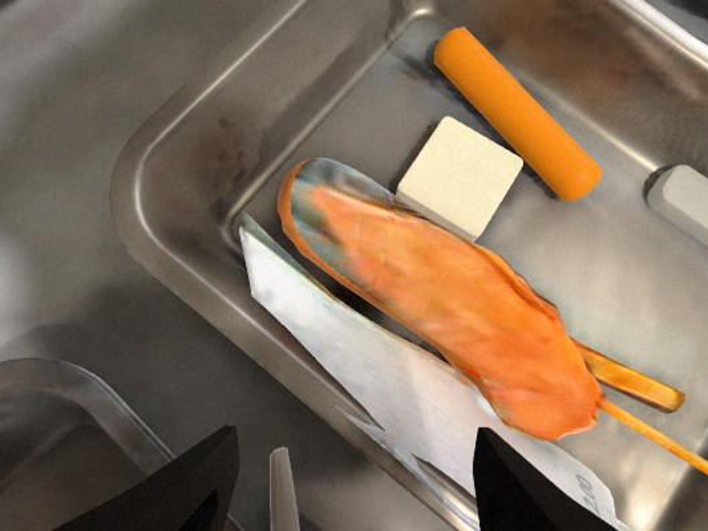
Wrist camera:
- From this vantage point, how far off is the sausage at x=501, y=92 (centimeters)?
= 18.5
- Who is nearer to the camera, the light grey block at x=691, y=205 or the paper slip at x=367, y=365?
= paper slip
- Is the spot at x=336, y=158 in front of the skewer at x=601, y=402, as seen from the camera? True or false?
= False.
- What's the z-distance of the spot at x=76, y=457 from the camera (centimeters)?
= 17.9
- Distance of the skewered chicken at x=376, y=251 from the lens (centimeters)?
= 17.6
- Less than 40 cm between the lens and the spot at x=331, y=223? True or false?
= True.
